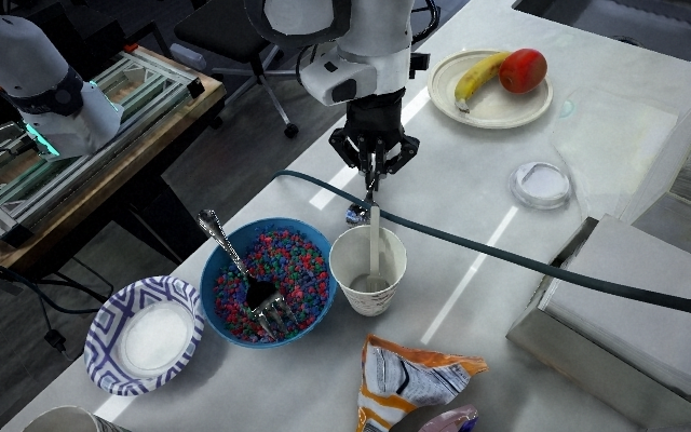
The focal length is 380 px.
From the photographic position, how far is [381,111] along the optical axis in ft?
1.540

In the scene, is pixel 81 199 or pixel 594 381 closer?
pixel 594 381

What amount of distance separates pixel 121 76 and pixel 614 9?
1386 millimetres

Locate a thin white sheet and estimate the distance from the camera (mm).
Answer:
[606,177], 598 mm

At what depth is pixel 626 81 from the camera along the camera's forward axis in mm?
715

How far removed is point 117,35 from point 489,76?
0.888 m

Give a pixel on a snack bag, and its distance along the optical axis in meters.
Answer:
(384, 368), 0.412 meters

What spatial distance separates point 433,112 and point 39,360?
162.4 centimetres

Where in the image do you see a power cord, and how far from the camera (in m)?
[595, 283], 0.274 m

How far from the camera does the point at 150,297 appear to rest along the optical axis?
1.740 feet

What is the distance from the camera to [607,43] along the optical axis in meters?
0.780

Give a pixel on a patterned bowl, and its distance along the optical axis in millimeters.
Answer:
(124, 338), 513 millimeters

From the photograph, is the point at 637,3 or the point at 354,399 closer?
the point at 354,399

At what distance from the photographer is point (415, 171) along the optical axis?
0.637m

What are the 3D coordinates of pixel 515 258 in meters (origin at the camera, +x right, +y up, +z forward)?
(0.148, -0.037, 0.330)

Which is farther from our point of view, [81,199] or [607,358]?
[81,199]

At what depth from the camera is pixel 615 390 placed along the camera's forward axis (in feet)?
1.301

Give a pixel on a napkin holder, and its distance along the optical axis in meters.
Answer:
(568, 360), 0.417 meters

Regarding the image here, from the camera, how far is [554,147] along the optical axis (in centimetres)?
64.2

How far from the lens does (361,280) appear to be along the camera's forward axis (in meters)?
0.529

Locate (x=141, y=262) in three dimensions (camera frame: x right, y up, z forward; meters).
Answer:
(-0.848, -0.196, 1.583)

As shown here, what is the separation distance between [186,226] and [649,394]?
1029 millimetres

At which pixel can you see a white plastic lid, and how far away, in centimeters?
[534,193], 57.5 centimeters
